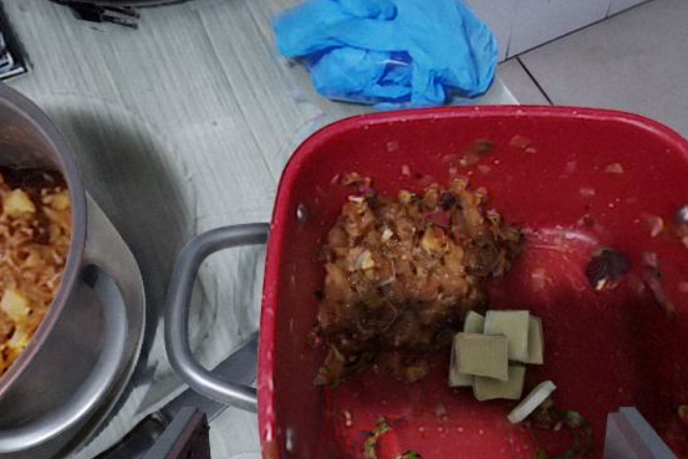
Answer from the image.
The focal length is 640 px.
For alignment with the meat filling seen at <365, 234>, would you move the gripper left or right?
left
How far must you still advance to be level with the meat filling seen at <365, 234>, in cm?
27.0
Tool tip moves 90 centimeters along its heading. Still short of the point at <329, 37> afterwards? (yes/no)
No.
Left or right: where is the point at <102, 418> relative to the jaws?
left
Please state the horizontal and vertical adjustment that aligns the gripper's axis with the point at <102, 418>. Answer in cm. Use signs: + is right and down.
(-18.2, 10.6)
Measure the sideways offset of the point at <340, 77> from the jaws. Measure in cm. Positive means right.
-4.5
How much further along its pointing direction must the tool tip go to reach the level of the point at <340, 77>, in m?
0.357
